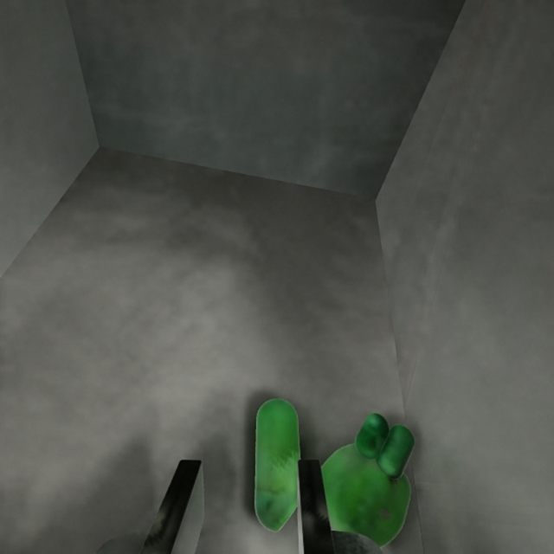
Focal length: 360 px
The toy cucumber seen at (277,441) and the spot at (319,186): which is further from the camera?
The spot at (319,186).

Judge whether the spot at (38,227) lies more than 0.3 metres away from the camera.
no

